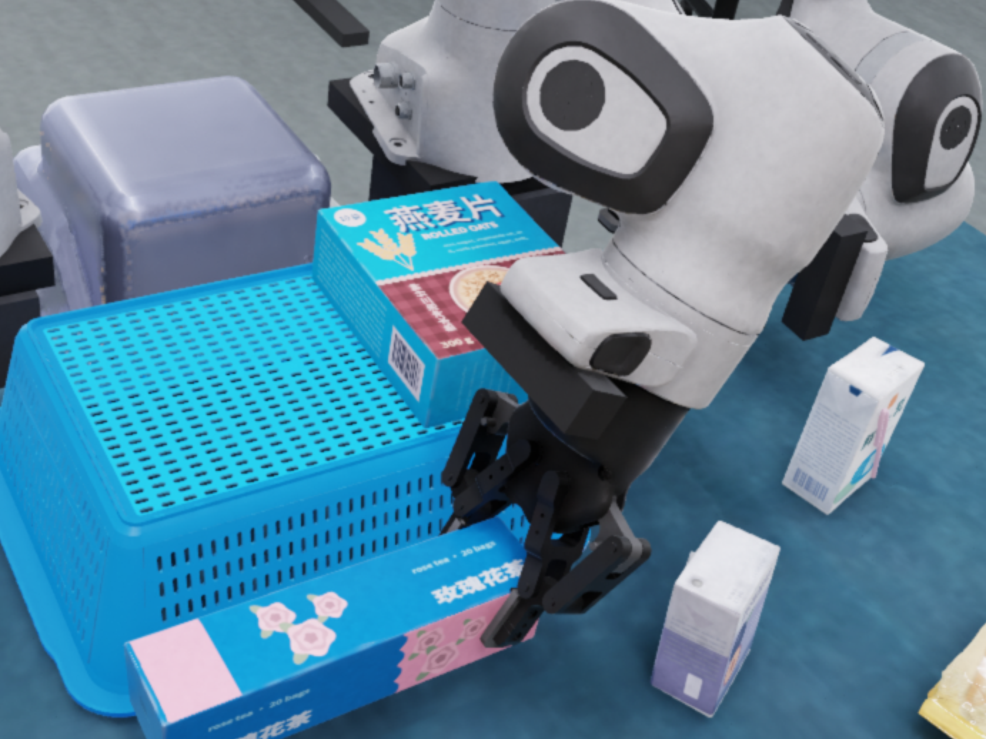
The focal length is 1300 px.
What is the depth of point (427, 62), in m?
1.142
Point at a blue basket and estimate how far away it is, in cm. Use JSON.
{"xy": [66, 578], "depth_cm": 73.8}
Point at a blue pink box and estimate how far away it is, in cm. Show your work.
Location: (204, 686)
Edge pixels: (309, 580), (360, 707)
Size in pixels = sqrt((360 - 309)^2 + (707 - 580)^2) = 137 px
Actual size ≈ 7.0 cm
Depth = focal length * actual size / size in pixels = 1300 * 7.0 / 137 = 66.4 cm
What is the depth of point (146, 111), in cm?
115.9
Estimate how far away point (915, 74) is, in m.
0.917
